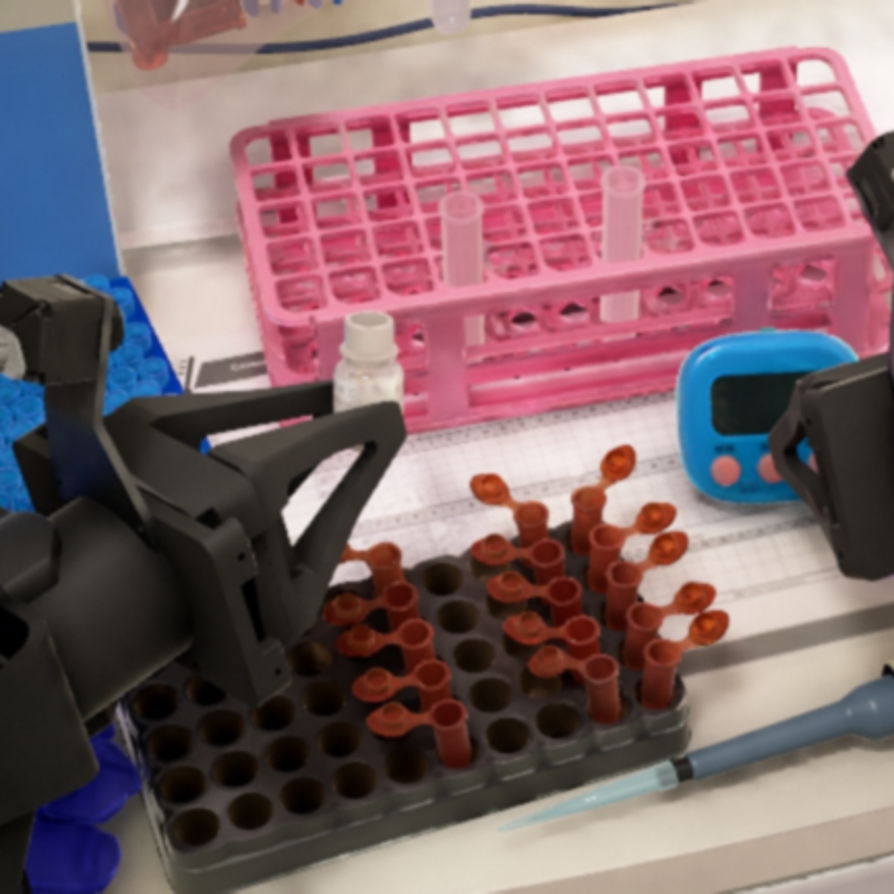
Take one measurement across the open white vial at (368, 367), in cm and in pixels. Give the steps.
Real span ~ 3.1 cm
Edges: (368, 310), (368, 403)
Apparent span = 403 - 310 = 93 px
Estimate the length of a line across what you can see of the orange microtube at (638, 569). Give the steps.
Real span ~ 3.6 cm
Edges: (606, 613), (668, 531)
Apparent span = sqrt((668 - 606)**2 + (613 - 531)**2) = 103 px
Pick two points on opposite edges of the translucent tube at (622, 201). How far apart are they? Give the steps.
Real span ~ 3.7 cm
Edges: (622, 165), (622, 260)
Apparent span = 260 - 165 = 95 px
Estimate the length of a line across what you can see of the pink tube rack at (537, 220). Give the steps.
Real span ~ 13.1 cm
Edges: (543, 81), (589, 405)
Apparent span = sqrt((589 - 543)**2 + (405 - 81)**2) = 327 px
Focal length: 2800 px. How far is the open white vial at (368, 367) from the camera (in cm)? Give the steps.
Distance from the camera = focal length * real span / apparent span = 2800 * 3.1 / 93 = 93.3 cm
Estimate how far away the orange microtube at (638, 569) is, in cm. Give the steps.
Distance from the camera = focal length * real span / apparent span = 2800 * 3.6 / 103 = 97.9 cm
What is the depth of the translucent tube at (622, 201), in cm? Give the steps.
Distance from the camera = focal length * real span / apparent span = 2800 * 3.7 / 95 = 109.1 cm
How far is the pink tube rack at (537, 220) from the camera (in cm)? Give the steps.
Distance from the camera = focal length * real span / apparent span = 2800 * 13.1 / 327 = 112.2 cm
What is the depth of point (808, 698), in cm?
100.2
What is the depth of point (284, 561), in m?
0.856
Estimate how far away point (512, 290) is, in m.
1.032
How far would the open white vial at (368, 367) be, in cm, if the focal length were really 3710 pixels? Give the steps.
Distance from the camera = focal length * real span / apparent span = 3710 * 3.1 / 93 = 123.7 cm
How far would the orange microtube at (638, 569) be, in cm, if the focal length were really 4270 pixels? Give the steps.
Distance from the camera = focal length * real span / apparent span = 4270 * 3.6 / 103 = 149.2 cm
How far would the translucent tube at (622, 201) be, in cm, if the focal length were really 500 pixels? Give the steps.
Distance from the camera = focal length * real span / apparent span = 500 * 3.7 / 95 = 19.5 cm
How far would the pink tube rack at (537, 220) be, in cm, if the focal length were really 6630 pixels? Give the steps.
Distance from the camera = focal length * real span / apparent span = 6630 * 13.1 / 327 = 265.6 cm
